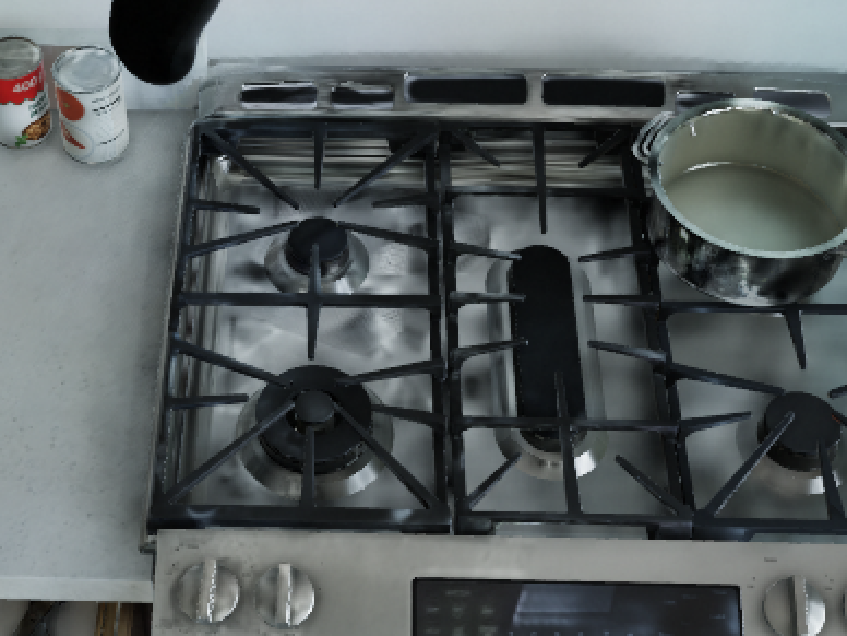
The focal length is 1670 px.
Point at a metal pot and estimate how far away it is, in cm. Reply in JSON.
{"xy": [721, 213], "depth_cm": 177.0}
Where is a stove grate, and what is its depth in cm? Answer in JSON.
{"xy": [228, 134], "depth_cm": 188.1}
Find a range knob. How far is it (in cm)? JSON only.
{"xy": [791, 597], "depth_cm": 147.1}
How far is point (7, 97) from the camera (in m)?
1.860
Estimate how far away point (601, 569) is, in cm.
150.4
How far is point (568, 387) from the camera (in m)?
1.669
